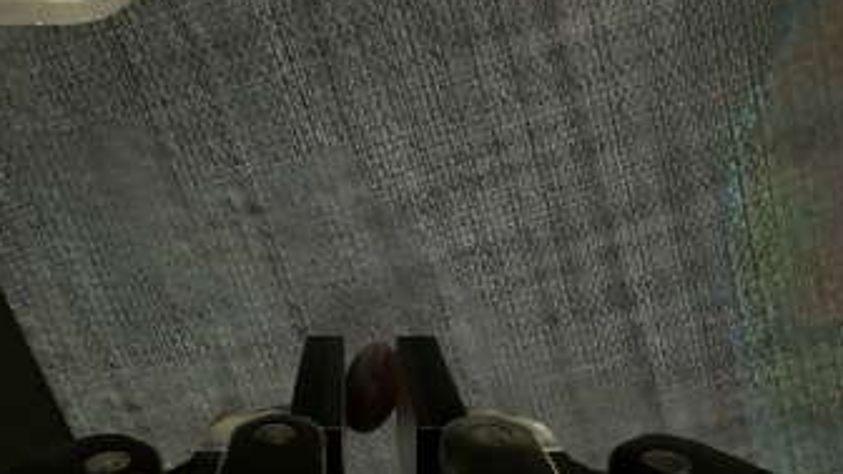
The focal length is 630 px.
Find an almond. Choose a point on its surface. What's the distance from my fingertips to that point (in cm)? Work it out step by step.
Where the fingertips would meet: pixel (371, 387), depth ~ 12.1 cm
Almond: pixel (370, 369), depth ~ 11.5 cm
Ahead = object depth - fingertip depth = 11.5 - 12.1 = -0.6 cm
Right of the fingertips ~ 0.0 cm
Down from the fingertips ~ -0.4 cm
Total distance = sqrt(ahead**2 + right**2 + down**2) = sqrt((-0.6)**2 + 0.0**2 + (-0.4)**2) = 0.7 cm
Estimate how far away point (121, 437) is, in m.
0.075
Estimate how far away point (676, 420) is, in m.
0.180
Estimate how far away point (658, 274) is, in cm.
16.9
